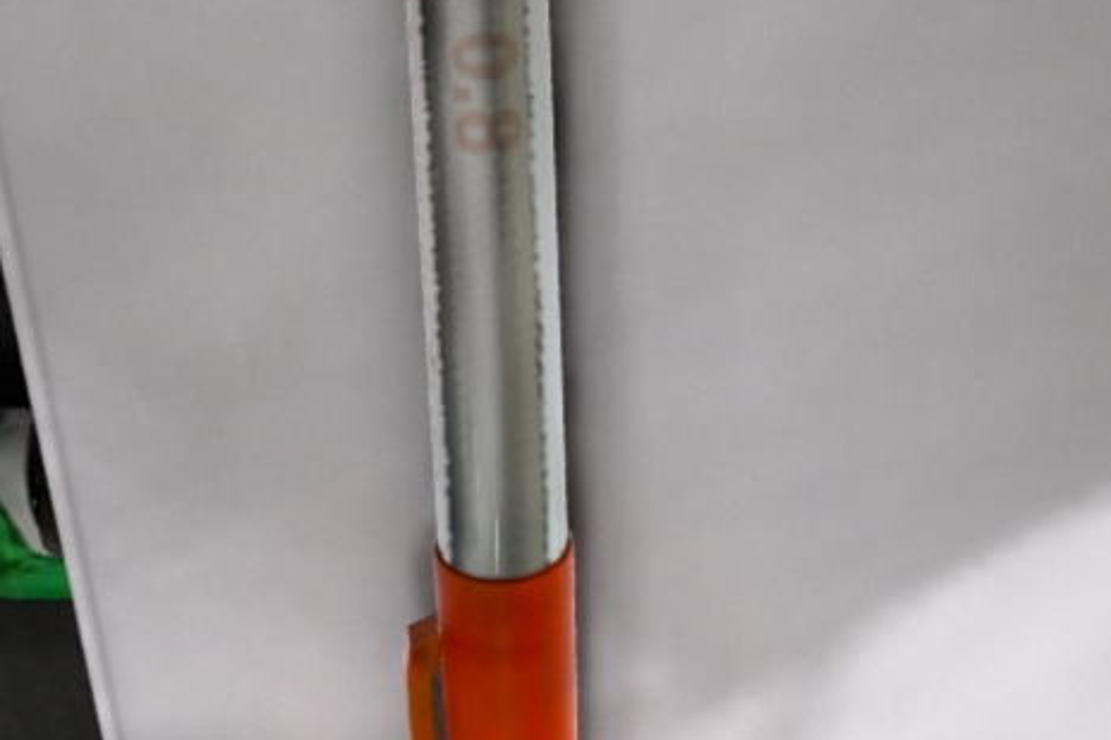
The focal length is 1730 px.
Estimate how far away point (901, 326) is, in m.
0.148
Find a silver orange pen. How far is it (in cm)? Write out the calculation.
Pixel: (499, 278)
Edge pixels: (412, 96), (550, 90)
Size in the image = sqrt((550 - 412)^2 + (96 - 90)^2) = 138 px
Real size: about 1.0 cm
Depth = focal length * real size / size in the image = 1730 * 1.0 / 138 = 12.5 cm
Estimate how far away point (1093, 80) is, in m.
0.136
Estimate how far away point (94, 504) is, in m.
0.160
